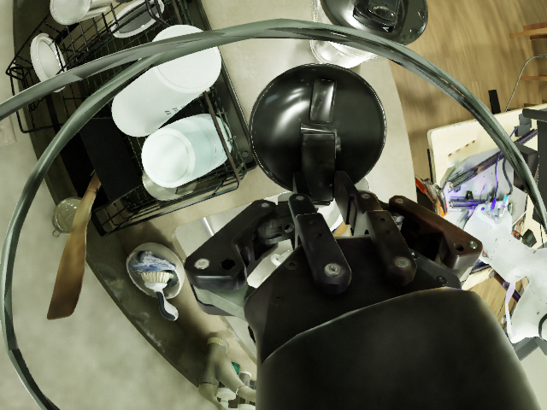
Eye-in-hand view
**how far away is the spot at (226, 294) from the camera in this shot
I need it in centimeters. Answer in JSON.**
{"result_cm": 8.2}

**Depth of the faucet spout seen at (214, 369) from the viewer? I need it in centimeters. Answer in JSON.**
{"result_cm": 47.8}

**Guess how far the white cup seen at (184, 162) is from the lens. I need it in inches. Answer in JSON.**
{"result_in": 9.4}

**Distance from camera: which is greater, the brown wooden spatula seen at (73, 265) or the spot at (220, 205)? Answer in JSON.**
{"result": "spot at (220, 205)"}

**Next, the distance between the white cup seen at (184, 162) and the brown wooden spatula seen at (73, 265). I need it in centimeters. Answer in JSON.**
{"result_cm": 19.4}

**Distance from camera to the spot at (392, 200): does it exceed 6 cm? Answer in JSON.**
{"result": true}

